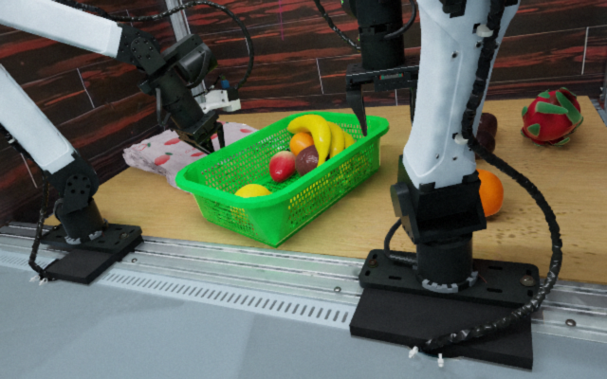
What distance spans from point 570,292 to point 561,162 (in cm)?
35.2

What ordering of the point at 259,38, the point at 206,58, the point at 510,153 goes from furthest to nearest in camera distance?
the point at 259,38 > the point at 510,153 > the point at 206,58

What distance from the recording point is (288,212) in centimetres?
64.3

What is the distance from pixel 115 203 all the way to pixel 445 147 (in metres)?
0.776

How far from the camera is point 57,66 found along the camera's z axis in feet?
3.306

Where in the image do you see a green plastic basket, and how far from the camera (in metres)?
(262, 217), 0.621 metres

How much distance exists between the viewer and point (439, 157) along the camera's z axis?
0.397 meters

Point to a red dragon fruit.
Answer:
(547, 116)

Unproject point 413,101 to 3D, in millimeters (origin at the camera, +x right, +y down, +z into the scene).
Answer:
(149, -118, 558)

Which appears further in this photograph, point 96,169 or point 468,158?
point 96,169

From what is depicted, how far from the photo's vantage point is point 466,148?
0.394 meters

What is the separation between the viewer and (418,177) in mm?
417

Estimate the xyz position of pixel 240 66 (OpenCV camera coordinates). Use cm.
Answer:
(-20.8, -40.4, 136.6)

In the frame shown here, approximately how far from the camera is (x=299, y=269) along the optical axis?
59.7 cm

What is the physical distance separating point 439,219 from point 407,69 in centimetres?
19.8

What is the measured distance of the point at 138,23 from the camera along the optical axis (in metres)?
1.230

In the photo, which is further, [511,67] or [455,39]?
[511,67]

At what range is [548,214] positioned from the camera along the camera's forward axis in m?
0.424

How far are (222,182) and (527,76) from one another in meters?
0.827
